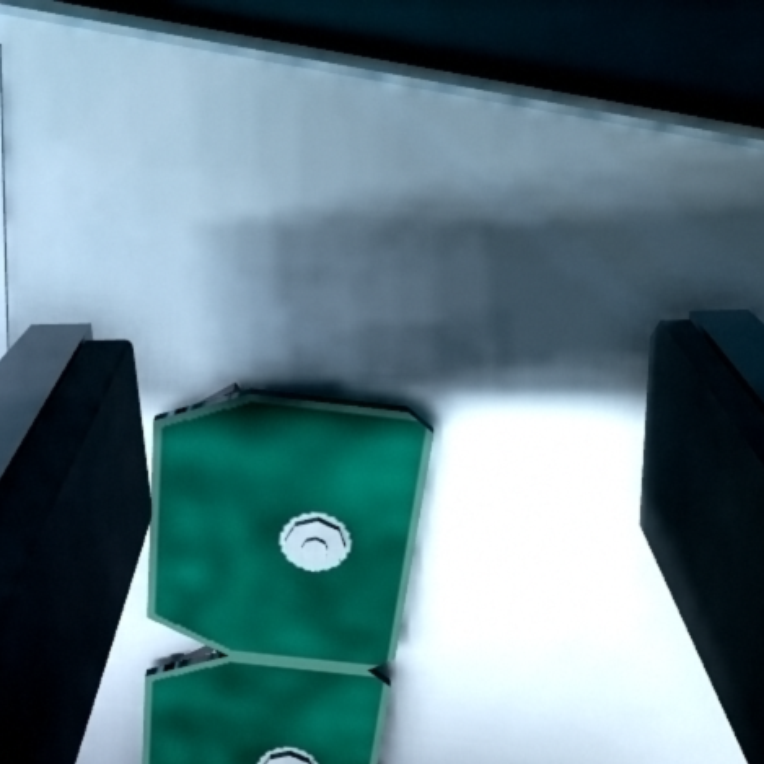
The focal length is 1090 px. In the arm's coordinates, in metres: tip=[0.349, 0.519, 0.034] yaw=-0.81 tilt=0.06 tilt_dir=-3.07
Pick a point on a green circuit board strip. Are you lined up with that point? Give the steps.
Green circuit board strip: at (282, 473)
Where the gripper would land: (393, 328)
Offset right in the image ≈ -0.010 m
Offset up in the image ≈ -0.013 m
Image right, in the arm's axes = (cos(yaw), sin(yaw)) = (cos(-0.81), sin(-0.81)) = (0.689, -0.724)
Image up, in the arm's axes = (-sin(yaw), cos(yaw)) = (0.724, 0.689)
Move = offset right * image right + offset up * image up = -0.010 * (0.689, -0.724) + (-0.013) * (0.724, 0.689) = (-0.016, -0.002) m
New position = tip + move = (0.349, 0.519) + (-0.016, -0.002) = (0.333, 0.517) m
Distance to move = sqrt((-0.016)^2 + (-0.002)^2) = 0.016 m
Lined up (within 0.02 m)? 0.016 < 0.02, so yes
